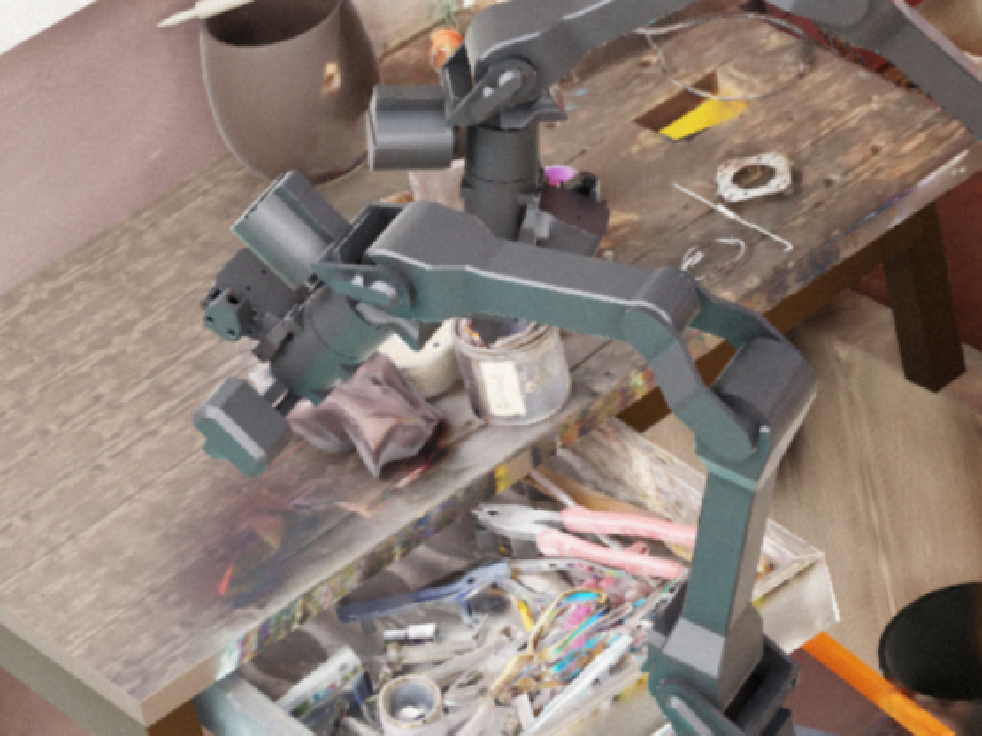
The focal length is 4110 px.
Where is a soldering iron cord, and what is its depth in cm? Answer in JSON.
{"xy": [759, 16], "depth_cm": 363.5}
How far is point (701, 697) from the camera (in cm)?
279.9
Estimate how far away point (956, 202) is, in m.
3.877
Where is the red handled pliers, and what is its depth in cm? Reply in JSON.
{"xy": [521, 517], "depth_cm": 330.2}
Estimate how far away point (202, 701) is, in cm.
324.0
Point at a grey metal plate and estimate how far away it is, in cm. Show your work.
Position in the image: (733, 195)
Opposite edges: (715, 182), (790, 171)
Size in pixels = √((790 − 715)² + (182 − 171)²) = 76 px
Real size ≈ 6.4 cm
Depth = focal length × real size / size in pixels = 4110 × 6.4 / 76 = 346.1 cm
